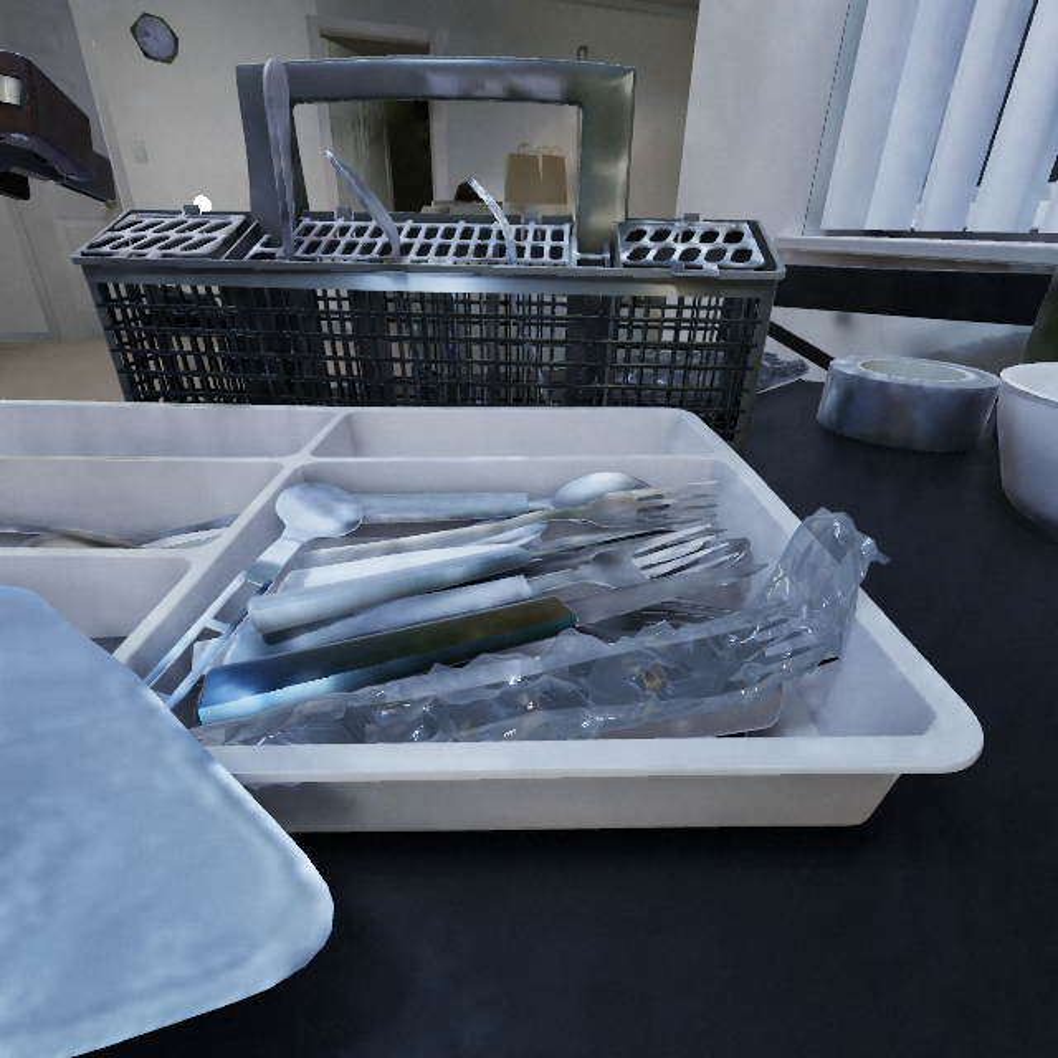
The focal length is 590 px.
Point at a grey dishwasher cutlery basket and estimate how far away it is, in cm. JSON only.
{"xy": [676, 268], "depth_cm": 35.7}
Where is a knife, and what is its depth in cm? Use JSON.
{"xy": [485, 637], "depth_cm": 18.6}
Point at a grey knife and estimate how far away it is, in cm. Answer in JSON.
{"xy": [266, 607], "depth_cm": 18.6}
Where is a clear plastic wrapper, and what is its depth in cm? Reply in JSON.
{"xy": [822, 577], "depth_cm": 18.4}
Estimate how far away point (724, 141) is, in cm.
106.0
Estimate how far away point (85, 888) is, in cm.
10.6
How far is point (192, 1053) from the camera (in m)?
0.120
